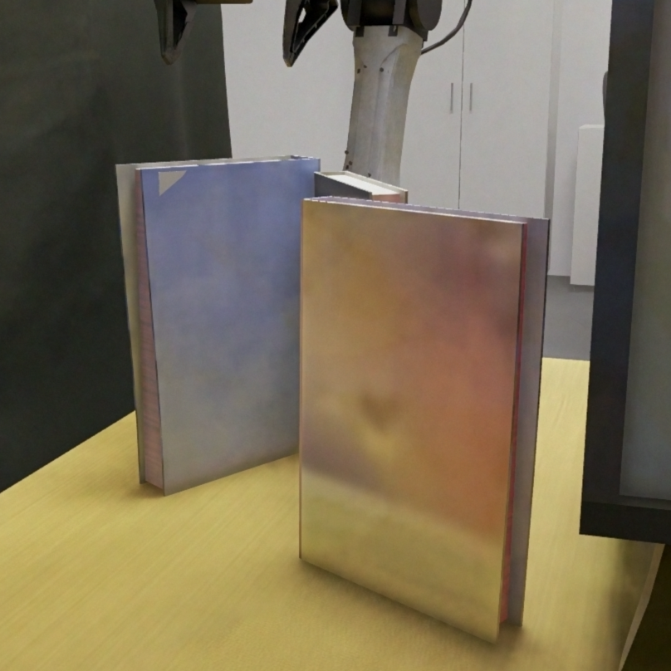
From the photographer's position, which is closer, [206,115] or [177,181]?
[177,181]

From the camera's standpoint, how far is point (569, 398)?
1002 millimetres

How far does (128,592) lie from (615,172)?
0.399m

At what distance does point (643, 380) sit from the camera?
41.3 centimetres

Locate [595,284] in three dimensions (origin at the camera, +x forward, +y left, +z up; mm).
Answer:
(399, -104, 20)

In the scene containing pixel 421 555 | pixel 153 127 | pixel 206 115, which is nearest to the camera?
pixel 421 555

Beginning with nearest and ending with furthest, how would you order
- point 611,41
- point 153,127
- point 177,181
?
point 611,41 → point 177,181 → point 153,127

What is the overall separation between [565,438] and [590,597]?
0.949 ft

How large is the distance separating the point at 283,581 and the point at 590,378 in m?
0.297

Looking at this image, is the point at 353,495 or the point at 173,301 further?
the point at 173,301

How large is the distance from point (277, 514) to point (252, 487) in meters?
0.055

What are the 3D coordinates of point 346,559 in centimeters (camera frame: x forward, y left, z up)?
(63.4, -0.7, -14.0)

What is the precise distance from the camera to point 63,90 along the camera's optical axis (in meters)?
1.265

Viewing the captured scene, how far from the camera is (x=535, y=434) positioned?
55.1 cm

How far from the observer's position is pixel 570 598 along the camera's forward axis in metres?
0.611

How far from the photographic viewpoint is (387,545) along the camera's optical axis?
607 mm

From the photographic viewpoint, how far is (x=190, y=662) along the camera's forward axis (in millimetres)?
547

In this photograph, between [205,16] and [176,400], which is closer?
[176,400]

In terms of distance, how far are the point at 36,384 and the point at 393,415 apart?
0.765 m

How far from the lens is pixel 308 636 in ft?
1.875

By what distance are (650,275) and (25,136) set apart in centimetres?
100.8

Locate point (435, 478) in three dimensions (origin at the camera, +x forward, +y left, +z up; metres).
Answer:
(0.572, -0.057, -0.081)

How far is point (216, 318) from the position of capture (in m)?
0.767
